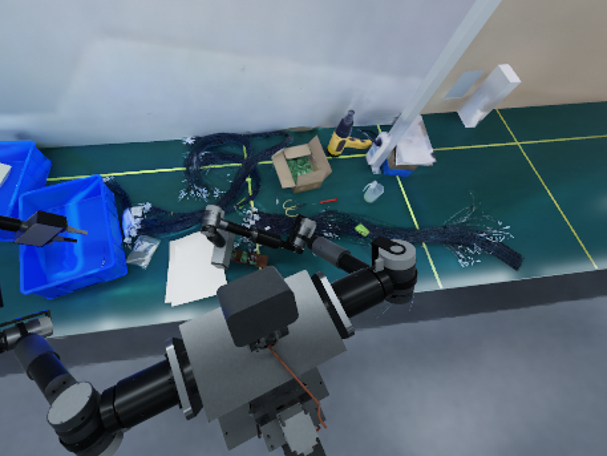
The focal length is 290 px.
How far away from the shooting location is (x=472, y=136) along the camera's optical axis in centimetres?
173.3

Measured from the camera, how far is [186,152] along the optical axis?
1.358 m

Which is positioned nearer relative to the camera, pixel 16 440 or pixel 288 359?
pixel 288 359

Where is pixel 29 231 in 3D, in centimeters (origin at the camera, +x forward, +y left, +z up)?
(79.0, 85.5, -1.5)

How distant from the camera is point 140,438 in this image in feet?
4.951

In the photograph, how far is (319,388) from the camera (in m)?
1.447

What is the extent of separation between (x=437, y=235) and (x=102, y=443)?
4.514 ft

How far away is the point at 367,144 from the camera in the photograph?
4.872 feet

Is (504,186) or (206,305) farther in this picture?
(504,186)

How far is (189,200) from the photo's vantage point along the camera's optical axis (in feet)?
4.186

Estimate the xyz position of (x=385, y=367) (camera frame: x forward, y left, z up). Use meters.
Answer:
(1.916, -0.459, -0.825)

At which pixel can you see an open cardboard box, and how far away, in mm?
(314, 181), 1346 mm

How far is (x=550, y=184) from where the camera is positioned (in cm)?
168.7

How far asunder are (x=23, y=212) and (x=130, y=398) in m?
0.940

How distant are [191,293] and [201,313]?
86 millimetres

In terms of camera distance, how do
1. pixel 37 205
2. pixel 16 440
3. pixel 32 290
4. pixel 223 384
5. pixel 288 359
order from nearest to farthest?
pixel 223 384, pixel 288 359, pixel 32 290, pixel 37 205, pixel 16 440

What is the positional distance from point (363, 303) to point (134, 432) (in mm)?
1589

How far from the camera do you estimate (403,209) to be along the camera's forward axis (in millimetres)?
1469
